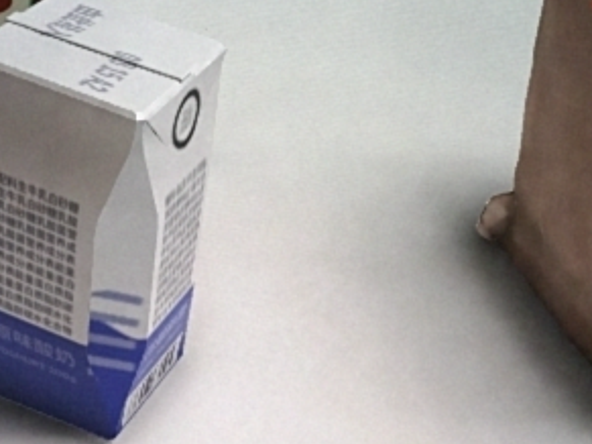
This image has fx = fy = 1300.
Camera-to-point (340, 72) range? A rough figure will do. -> about 52cm
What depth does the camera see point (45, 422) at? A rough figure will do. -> about 33cm
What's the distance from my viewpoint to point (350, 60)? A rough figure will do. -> about 54cm
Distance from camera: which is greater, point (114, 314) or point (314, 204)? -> point (314, 204)
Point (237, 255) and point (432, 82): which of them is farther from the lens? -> point (432, 82)
